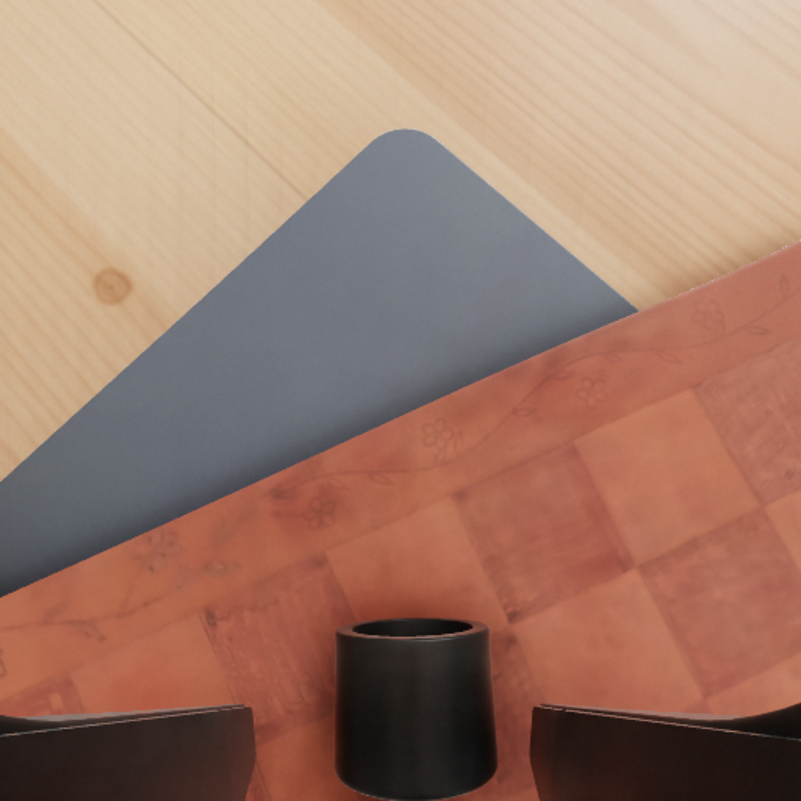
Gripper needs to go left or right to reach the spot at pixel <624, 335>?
Right.
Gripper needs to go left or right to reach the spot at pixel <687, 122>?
Right.
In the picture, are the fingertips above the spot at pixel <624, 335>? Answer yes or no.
No.
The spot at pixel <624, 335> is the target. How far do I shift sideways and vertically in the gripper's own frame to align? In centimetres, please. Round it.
Right by 5 centimetres, then up by 6 centimetres.
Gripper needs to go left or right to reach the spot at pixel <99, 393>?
Left.
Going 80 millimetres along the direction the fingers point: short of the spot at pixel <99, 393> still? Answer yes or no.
No.
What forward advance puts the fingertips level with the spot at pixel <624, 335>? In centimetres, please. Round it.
Around 5 centimetres.
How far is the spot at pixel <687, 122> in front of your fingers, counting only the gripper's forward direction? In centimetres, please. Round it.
Around 8 centimetres.
